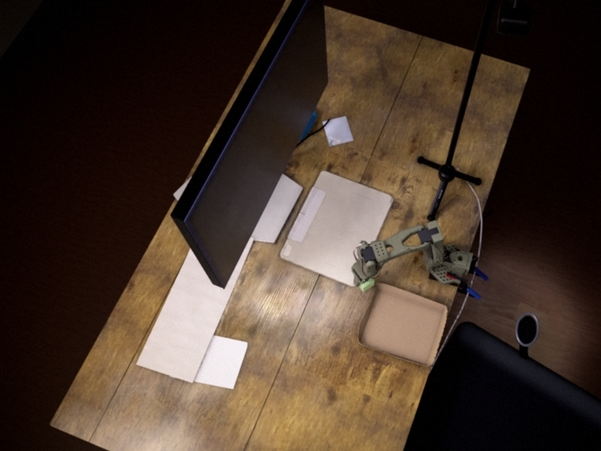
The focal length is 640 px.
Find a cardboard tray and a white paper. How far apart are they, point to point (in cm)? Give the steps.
Cardboard tray: at (409, 337), depth ≈ 159.9 cm
White paper: at (227, 366), depth ≈ 156.3 cm
Offset in the image plane ≈ 45.3 cm
Depth offset = 159.9 - 156.3 = 3.6 cm
Total distance = √(offset in the image plane² + depth offset²) = √(45.3² + 3.6²) = 45.4 cm
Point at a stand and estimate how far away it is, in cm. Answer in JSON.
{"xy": [449, 171], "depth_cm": 166.8}
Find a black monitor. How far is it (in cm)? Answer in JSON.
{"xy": [231, 188], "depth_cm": 129.7}
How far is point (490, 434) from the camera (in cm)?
164.5
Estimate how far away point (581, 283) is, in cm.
230.3
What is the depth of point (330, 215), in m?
1.721
